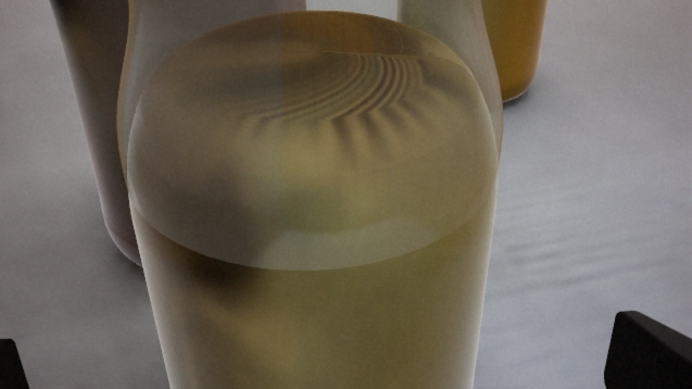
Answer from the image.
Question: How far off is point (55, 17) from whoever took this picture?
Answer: About 176 mm.

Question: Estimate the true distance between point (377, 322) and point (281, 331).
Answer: About 14 mm.

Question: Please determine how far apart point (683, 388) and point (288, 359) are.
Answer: About 54 mm.

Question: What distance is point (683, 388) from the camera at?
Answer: About 92 mm.

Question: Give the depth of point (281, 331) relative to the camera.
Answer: About 108 mm.

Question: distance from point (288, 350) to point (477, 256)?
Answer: About 33 mm.

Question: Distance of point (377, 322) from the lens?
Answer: About 109 mm.

